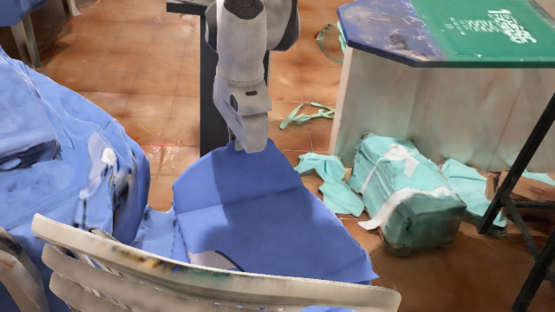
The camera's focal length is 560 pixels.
Query: How far into the scene is the black metal machine stand at (541, 130), counting from the camera, in feet? Tell me briefly.
Result: It's 5.5 ft away.
Query: Could you work out the distance between the mint green fabric strips at (302, 118) and the black metal machine stand at (541, 130), in feet? Tell me briefly.
Result: They're about 3.5 ft apart.
Query: How far off is the mint green fabric strips at (302, 118) from whoever took this picture, in feet? Tell me briefly.
Result: It's roughly 8.2 ft from the lens.
